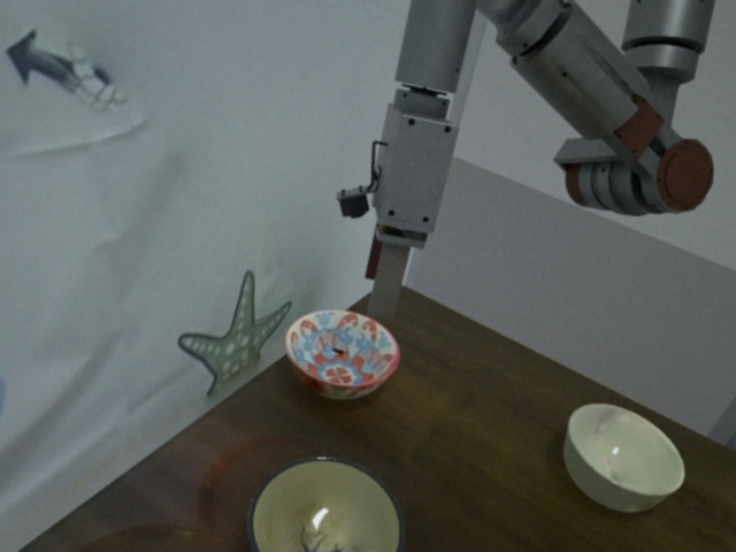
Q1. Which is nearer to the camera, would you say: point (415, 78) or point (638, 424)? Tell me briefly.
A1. Point (415, 78), by the look of it.

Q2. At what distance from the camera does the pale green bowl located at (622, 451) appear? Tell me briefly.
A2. Roughly 58.6 centimeters from the viewpoint.

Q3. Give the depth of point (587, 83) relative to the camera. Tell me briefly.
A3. Around 50.1 centimeters.

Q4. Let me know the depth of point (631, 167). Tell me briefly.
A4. Maybe 57.1 centimeters.

